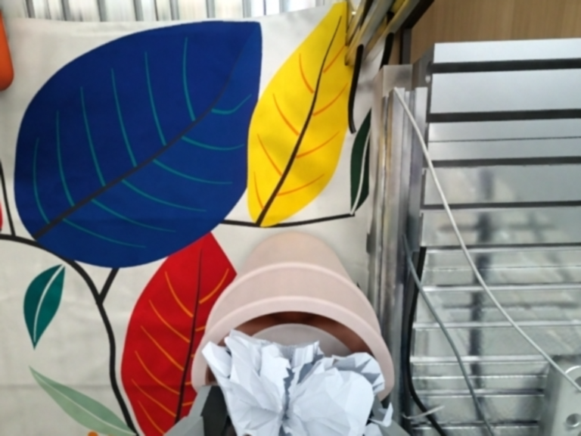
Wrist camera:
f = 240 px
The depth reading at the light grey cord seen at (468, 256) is 19.9 centimeters.
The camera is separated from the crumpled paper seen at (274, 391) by 10.5 centimeters.
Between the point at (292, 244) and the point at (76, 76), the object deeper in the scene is the point at (76, 76).
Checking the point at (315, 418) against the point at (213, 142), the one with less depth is the point at (315, 418).
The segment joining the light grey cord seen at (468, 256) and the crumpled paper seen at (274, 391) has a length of 18.6 centimeters.
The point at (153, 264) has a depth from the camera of 31.4 centimeters.
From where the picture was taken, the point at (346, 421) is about 9.1 centimeters away.
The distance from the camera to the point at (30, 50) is 27.2 centimeters.
